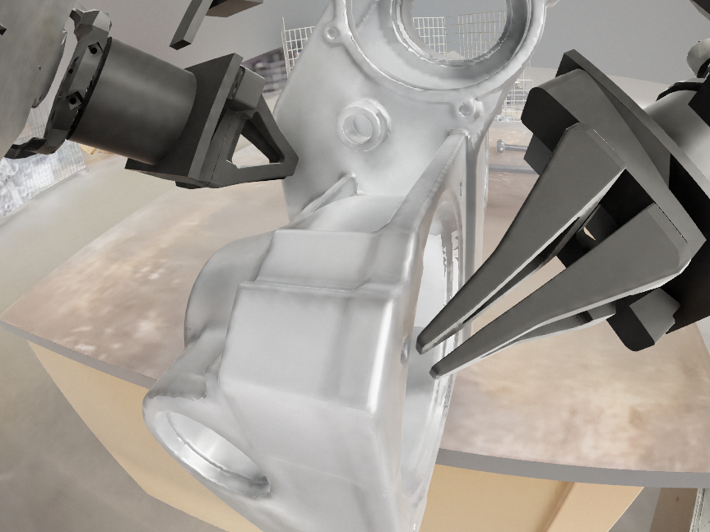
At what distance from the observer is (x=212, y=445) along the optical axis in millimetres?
195

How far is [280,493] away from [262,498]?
0.02 meters

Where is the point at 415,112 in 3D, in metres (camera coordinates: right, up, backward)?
(0.036, 0.097, -0.245)

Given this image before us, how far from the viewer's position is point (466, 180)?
25.4cm

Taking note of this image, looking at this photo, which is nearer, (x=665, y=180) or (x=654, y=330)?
(x=665, y=180)

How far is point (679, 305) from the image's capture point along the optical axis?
0.401ft

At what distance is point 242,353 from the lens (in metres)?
0.12

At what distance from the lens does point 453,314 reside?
106 millimetres

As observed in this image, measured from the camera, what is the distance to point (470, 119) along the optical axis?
232mm

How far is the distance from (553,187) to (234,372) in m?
0.10

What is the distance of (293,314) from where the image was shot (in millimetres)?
117

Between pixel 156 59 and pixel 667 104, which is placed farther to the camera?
pixel 156 59

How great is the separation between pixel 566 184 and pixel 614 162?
0.02m

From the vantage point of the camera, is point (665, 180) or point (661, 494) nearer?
point (665, 180)

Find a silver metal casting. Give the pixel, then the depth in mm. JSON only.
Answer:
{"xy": [379, 126], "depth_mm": 247}

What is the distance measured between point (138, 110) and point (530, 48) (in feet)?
0.68

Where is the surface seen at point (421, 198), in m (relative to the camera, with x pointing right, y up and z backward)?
(0.024, 0.025, -0.148)

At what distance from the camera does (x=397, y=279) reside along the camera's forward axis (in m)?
0.12
